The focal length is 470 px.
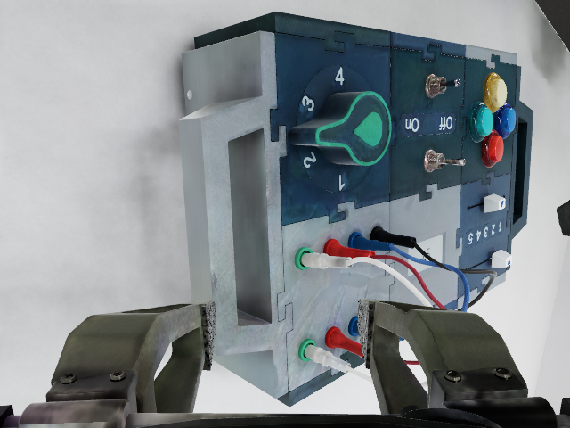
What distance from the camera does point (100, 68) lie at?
25.7 cm

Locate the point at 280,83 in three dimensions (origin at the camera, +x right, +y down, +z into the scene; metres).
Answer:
(-0.003, -0.068, 0.242)

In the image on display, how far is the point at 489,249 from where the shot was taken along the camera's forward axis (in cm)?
43.8

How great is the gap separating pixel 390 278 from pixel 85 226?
0.666ft

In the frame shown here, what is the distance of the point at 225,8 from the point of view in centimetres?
30.7

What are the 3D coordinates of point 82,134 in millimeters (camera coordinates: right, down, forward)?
(-111, -44, 255)

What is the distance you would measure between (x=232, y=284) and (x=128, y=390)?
0.134 meters

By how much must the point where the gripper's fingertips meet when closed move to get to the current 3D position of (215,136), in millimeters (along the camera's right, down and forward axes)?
(-34, -76, 35)

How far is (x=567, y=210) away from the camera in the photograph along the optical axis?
0.640 ft

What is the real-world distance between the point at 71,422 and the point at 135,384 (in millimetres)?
16

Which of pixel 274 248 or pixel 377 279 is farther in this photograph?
pixel 377 279

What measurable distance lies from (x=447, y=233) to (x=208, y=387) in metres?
0.221

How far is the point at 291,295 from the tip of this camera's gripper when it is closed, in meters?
0.082

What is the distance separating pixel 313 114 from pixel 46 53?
0.142m

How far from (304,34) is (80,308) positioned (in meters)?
0.197

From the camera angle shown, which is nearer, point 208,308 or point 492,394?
point 492,394

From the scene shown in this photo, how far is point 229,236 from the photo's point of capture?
9.08 inches

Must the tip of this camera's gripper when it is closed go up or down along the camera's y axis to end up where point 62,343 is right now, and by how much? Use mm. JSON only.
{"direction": "down", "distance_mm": 33}

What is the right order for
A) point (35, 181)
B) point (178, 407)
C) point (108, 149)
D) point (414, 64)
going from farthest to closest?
point (414, 64), point (108, 149), point (35, 181), point (178, 407)

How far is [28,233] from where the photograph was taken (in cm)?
24.2

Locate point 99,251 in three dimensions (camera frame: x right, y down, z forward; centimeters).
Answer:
(-10.7, 2.2, 26.9)

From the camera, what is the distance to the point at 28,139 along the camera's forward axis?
0.779 feet

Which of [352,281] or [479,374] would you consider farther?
[352,281]

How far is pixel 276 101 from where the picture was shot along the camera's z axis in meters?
0.241

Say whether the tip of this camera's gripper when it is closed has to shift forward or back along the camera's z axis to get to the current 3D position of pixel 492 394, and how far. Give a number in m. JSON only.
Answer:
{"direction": "back", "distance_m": 0.083}

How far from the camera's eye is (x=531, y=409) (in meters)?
0.096

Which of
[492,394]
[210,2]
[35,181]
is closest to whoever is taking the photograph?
[492,394]
